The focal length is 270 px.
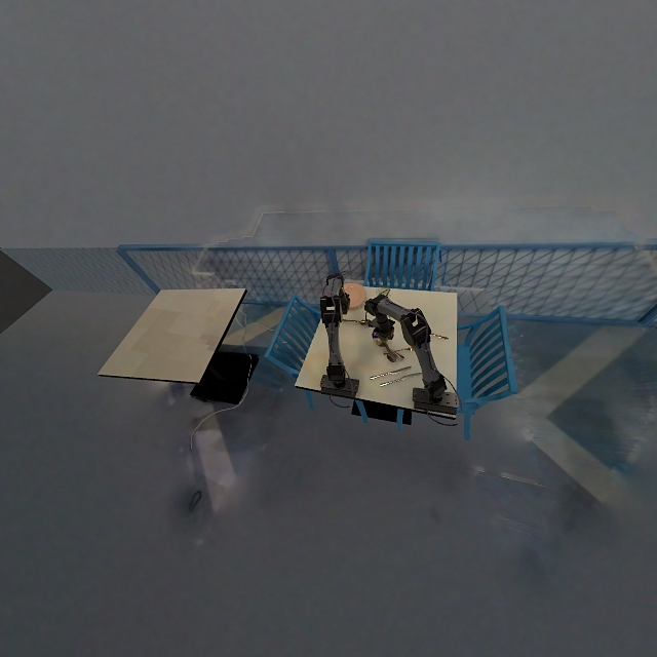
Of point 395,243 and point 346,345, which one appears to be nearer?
point 346,345

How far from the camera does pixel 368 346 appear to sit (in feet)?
4.961

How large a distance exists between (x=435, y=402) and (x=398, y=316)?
0.458m

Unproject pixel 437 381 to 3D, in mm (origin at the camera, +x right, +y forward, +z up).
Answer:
(464, 1134, -224)

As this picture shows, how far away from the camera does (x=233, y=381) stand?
2420 mm

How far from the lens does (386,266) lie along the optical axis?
6.827ft

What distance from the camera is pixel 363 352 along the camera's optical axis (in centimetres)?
149.2

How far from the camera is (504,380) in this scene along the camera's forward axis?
1242 millimetres

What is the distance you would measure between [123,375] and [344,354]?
1.426m

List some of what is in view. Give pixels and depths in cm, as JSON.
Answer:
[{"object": "blue chair", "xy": [415, 287], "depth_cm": 211.4}]

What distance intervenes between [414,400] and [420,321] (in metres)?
0.418

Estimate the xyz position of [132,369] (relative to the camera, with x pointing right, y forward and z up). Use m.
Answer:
(-1.268, 1.732, -0.263)

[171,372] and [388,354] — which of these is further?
[171,372]

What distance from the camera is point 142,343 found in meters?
1.867

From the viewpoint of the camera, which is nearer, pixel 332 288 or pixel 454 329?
pixel 332 288

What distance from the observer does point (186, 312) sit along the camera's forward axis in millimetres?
1988

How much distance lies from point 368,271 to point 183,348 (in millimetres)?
1424

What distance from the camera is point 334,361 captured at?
127.1 cm
